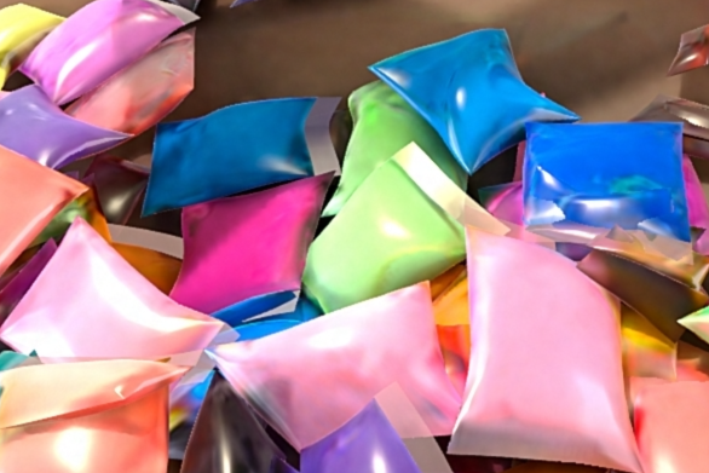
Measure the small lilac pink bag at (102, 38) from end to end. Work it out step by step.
Actual size ≈ 6.6 cm
Opposite edges: (36, 83), (159, 0)
Size in pixels = √((159 - 36)² + (83 - 0)²) = 148 px
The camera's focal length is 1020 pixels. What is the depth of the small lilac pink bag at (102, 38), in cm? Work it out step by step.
Distance from the camera = focal length × actual size / size in pixels = 1020 × 6.6 / 148 = 45.5 cm
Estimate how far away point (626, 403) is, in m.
0.276
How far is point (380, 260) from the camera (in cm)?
31.5
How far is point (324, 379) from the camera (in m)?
0.265
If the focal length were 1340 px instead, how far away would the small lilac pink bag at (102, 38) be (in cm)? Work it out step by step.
Distance from the camera = focal length × actual size / size in pixels = 1340 × 6.6 / 148 = 59.8 cm
